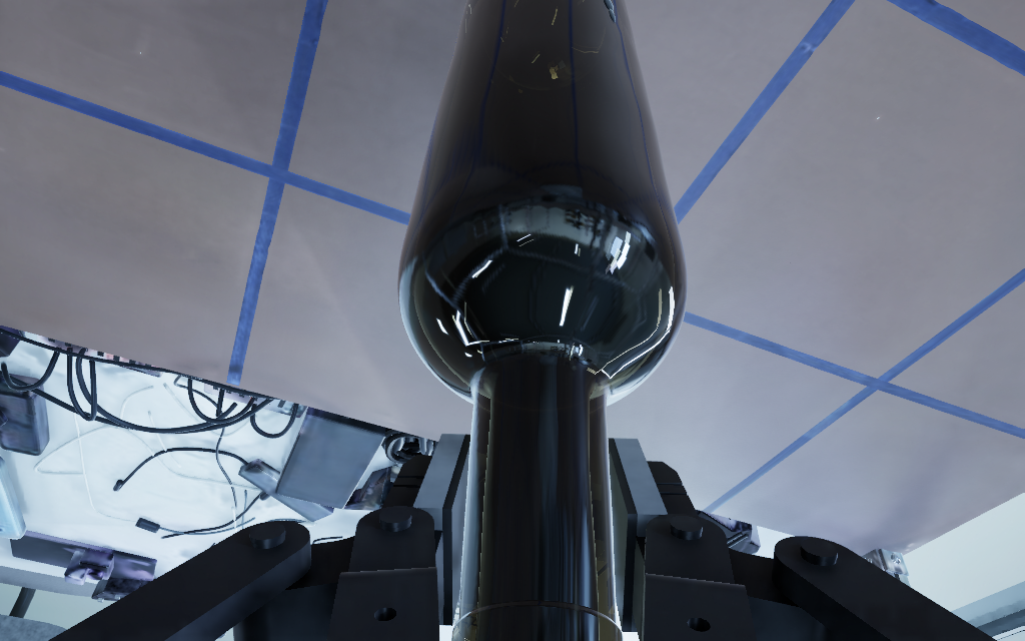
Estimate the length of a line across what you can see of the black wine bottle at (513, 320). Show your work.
Physical size ≈ 6.5 cm
Opposite edges: (402, 320), (682, 320)
Apparent size = 682 - 402 = 280 px
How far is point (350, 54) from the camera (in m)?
0.38
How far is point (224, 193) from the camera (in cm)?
45.3
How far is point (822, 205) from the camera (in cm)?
44.1
